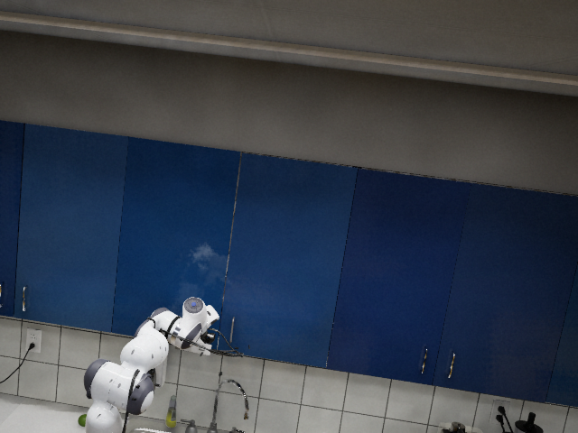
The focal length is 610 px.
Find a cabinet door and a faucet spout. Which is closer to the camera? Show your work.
Cabinet door: pixel (293, 313), depth ≈ 247.3 cm
Faucet spout: pixel (215, 410), depth ≈ 289.1 cm
Compare the depths: 247.3 < 289.1
Answer: cabinet door
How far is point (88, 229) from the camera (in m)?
2.505
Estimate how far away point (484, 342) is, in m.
2.409
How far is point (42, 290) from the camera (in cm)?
257.2
